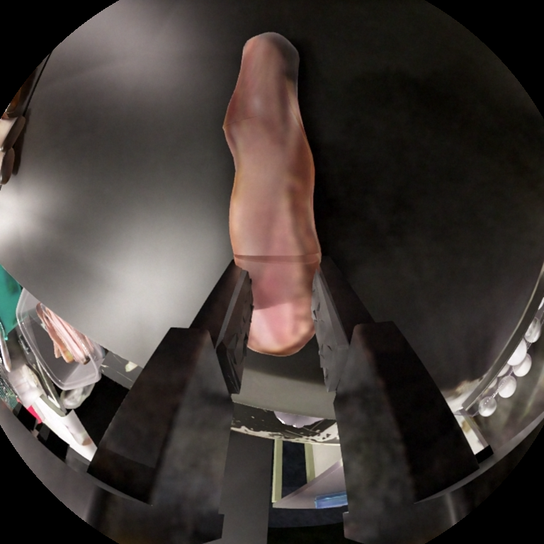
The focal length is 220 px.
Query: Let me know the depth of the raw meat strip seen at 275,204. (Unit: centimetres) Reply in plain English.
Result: By my estimate, the raw meat strip seen at 275,204 is 5.4 cm from the camera.
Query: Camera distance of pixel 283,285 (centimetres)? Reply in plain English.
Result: By my estimate, pixel 283,285 is 6.2 cm from the camera.
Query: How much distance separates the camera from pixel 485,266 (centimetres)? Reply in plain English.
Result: The camera sees pixel 485,266 at a depth of 8.1 cm.
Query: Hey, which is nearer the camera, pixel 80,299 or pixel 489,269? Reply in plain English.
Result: The nearer to the camera, of pixel 80,299 and pixel 489,269, is pixel 489,269.
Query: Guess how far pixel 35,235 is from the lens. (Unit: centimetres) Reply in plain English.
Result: Measured from the camera, pixel 35,235 is 9.1 cm away.
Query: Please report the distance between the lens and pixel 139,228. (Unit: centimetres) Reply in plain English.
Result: From the lens, pixel 139,228 is about 8.6 cm away.
